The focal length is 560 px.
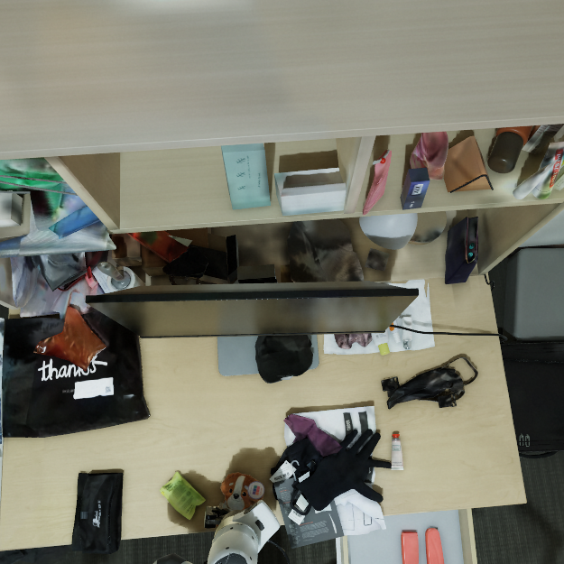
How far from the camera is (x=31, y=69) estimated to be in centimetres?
71.1

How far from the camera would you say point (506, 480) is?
1.298 metres

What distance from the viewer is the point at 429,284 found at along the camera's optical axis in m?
1.417

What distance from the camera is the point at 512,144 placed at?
0.924m

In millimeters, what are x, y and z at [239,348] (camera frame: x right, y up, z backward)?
(-104, -166, -1379)

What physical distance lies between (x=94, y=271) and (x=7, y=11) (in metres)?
0.737

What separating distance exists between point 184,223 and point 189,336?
0.345 meters

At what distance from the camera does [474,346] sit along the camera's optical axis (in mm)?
1376

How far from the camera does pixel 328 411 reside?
1.320 metres

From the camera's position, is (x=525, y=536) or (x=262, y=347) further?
(x=525, y=536)

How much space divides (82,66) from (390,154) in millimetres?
435

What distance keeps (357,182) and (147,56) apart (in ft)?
1.109

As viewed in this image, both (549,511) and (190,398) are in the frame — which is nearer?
(190,398)

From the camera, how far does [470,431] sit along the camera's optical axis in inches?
52.22

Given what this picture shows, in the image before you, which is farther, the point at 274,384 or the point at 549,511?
the point at 549,511

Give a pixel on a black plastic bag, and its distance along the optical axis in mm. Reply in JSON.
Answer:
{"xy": [62, 397], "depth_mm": 1348}

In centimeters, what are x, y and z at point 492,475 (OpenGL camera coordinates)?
(49.9, -45.8, -130.1)

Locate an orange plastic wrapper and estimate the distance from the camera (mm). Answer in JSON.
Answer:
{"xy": [74, 332], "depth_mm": 1362}

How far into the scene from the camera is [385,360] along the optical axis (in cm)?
137.2
